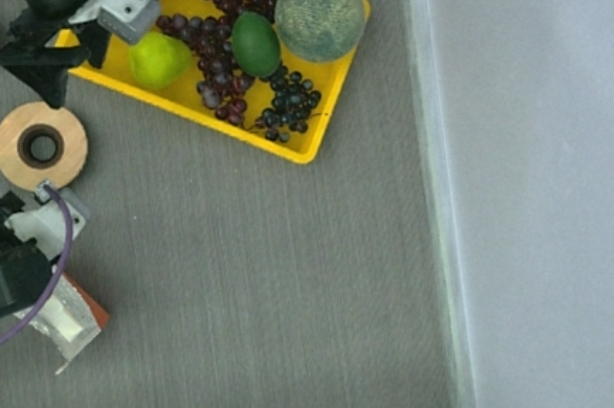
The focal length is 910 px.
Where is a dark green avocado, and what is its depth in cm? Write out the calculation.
Pixel: (251, 27)
Edge pixels: (244, 11), (266, 76)
Apparent size = sqrt((266 - 244)**2 + (76 - 11)**2) = 69 px
True size ~ 9.1 cm
Distance = focal length * true size / apparent size = 910 * 9.1 / 69 = 120.0 cm
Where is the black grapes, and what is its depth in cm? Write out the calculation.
Pixel: (281, 104)
Edge pixels: (271, 103), (320, 91)
Apparent size = sqrt((320 - 271)**2 + (103 - 91)**2) = 50 px
True size ~ 7.2 cm
Distance = focal length * true size / apparent size = 910 * 7.2 / 50 = 131.0 cm
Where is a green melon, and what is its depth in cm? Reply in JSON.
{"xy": [322, 31], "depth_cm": 117.4}
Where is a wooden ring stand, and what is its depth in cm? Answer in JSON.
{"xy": [61, 128], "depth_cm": 122.7}
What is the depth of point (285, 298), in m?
1.278
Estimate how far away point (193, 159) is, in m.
1.277
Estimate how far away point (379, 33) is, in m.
1.330
